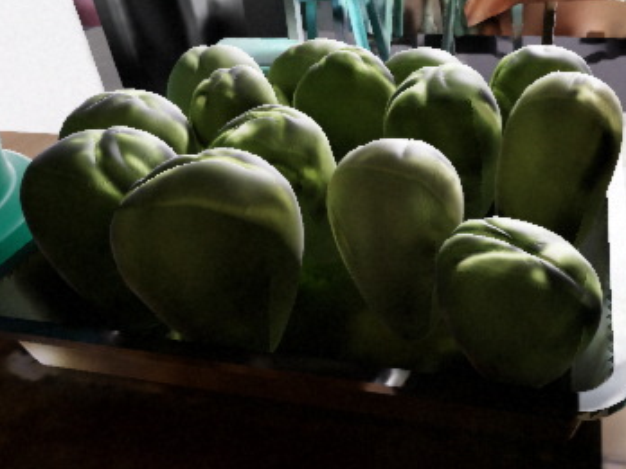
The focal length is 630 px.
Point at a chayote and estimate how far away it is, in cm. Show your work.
Position in the image: (522, 313)
Opposite edges: (451, 235), (575, 359)
Size in pixels = √((575 − 451)² + (359 − 235)²) = 175 px
True size ≈ 6.7 cm
Distance from the camera = focal length × true size / size in pixels = 630 × 6.7 / 175 = 24.1 cm
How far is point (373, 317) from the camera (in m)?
0.37
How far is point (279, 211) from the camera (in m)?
0.26
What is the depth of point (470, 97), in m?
0.34
